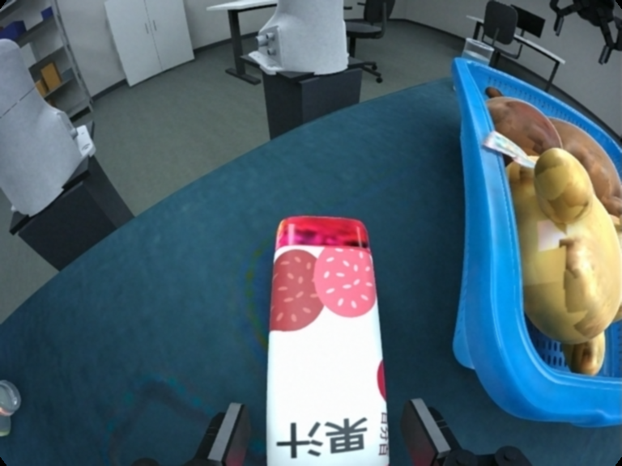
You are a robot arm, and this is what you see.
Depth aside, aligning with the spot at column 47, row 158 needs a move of 35.1 cm to the left and 17.4 cm up.
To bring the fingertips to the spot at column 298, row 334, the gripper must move 1.3 cm to the left, 4.2 cm up and 0.9 cm forward.
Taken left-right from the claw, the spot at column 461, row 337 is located 7.6 cm to the right.
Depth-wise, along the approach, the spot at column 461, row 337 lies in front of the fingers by 2.1 cm.
